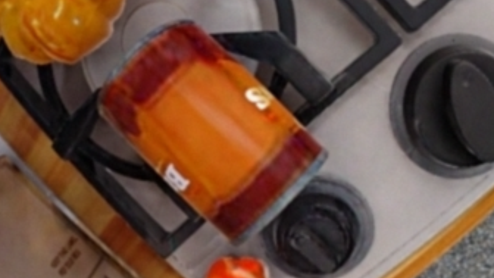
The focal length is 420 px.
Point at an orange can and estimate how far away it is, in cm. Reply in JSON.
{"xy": [260, 174], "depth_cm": 11.4}
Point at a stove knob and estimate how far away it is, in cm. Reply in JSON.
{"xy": [474, 130], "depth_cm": 13.8}
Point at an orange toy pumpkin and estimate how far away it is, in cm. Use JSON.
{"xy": [72, 8], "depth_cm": 11.2}
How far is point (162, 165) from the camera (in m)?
0.122
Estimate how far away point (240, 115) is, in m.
0.115
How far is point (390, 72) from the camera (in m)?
0.157
